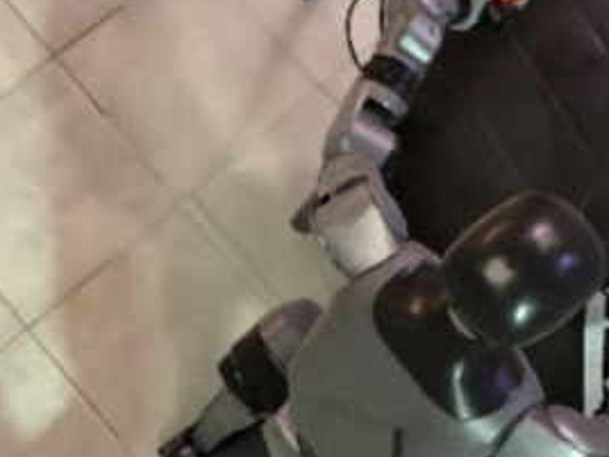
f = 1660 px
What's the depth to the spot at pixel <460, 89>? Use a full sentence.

The camera is separated from the spot at pixel <460, 89> by 2.01 m.

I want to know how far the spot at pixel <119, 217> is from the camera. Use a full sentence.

The spot at pixel <119, 217> sits 2.67 m from the camera.

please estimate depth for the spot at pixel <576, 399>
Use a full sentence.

The z-distance from the camera to the spot at pixel <576, 399> is 1.93 m.

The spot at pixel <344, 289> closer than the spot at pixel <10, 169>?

yes

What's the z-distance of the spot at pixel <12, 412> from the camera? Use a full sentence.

From the viewpoint of this photo, the spot at pixel <12, 412> is 2.54 m away.

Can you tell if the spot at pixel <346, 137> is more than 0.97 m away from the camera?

yes

